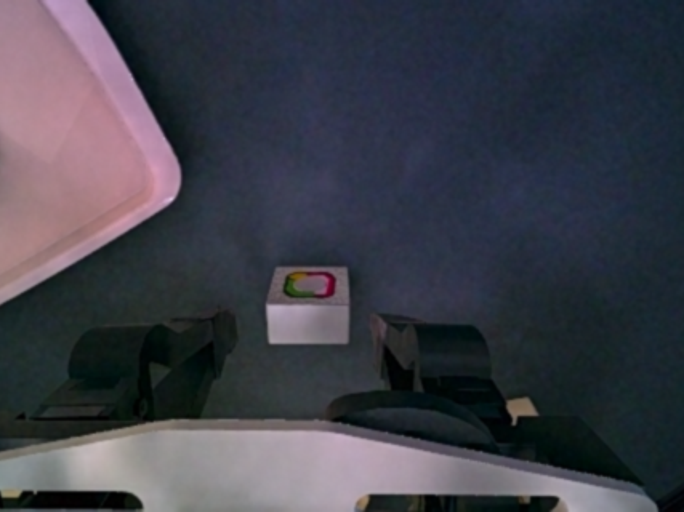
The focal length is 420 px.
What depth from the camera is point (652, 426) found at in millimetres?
272

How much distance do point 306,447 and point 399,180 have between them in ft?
0.488

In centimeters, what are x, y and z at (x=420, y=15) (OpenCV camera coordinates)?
(3.2, -9.8, 17.3)

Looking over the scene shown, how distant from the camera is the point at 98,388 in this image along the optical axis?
109mm

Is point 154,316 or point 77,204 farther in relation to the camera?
point 154,316

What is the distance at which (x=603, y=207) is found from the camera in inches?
8.25

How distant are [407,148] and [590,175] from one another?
8.8 cm

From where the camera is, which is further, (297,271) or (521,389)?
(521,389)

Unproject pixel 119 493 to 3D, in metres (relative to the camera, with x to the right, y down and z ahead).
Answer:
(-0.057, 0.061, 0.108)

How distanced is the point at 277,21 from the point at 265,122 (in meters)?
0.040

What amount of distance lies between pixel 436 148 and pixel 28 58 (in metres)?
0.179

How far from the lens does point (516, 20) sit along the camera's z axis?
0.175 meters

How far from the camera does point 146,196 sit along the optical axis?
194 mm

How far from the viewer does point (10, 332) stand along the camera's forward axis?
0.768 ft

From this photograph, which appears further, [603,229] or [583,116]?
[603,229]

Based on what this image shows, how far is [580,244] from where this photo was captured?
218 millimetres

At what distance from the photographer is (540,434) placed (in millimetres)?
96

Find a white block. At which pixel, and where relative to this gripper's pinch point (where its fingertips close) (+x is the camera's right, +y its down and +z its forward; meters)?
(313,290), offset (0.004, -0.014, -0.001)
